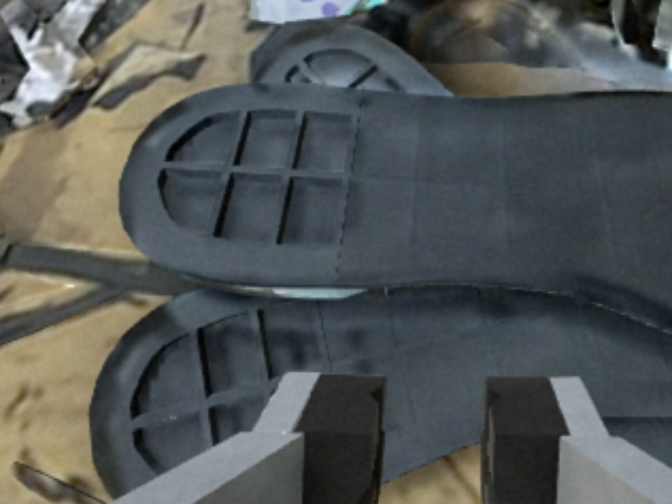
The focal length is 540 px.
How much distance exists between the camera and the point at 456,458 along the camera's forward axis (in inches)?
7.67

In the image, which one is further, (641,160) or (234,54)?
(234,54)

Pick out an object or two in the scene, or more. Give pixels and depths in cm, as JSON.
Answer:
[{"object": "torn wrapper", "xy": [35, 90], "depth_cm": 25.4}, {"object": "dark grey shoe sole", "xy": [243, 160], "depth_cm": 19.4}]

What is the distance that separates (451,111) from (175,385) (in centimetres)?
12.4

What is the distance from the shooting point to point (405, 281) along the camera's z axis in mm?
167

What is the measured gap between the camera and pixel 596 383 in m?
0.175

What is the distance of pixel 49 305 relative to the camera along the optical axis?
22.9 centimetres

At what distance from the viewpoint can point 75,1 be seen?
26.8cm

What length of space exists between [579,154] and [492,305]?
0.198 ft

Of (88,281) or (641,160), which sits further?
(88,281)

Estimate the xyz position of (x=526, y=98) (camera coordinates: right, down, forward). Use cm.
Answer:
(7.1, -5.6, 18.6)

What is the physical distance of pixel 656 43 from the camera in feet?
0.594

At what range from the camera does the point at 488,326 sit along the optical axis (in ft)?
0.595

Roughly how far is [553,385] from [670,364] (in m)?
0.123

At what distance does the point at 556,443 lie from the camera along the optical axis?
70 millimetres

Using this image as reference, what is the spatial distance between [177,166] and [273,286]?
0.053 m

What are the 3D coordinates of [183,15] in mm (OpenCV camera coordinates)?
(-68, -110, 256)
